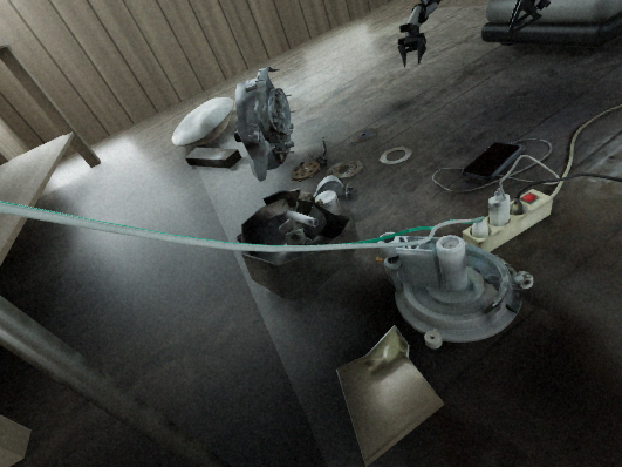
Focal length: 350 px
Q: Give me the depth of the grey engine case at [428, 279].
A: 56.8 cm or so.
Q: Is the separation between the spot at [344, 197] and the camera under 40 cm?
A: no
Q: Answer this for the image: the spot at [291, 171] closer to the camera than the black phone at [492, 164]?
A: no
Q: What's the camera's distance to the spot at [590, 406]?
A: Its depth is about 44.1 cm.
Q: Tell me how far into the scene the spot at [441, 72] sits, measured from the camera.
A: It's roughly 146.5 cm from the lens.
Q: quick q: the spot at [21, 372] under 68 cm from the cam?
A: no
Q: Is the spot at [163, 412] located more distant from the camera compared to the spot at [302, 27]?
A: no
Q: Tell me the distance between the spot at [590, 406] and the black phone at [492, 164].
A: Just about 57.2 cm.
